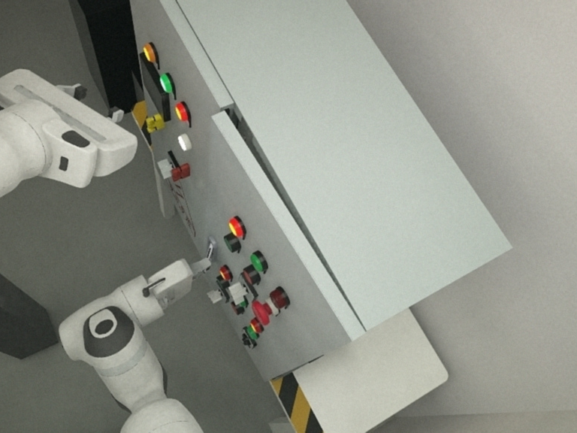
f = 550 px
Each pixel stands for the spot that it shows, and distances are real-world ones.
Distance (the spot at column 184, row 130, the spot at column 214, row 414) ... 1.407m
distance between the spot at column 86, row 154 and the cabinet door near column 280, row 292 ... 0.324m
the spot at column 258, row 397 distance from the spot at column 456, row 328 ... 0.984m
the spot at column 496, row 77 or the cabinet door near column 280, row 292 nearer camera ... The cabinet door near column 280, row 292
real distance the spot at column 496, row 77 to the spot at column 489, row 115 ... 0.075m
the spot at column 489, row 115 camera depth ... 0.966m
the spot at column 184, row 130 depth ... 0.971m
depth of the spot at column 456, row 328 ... 1.384m
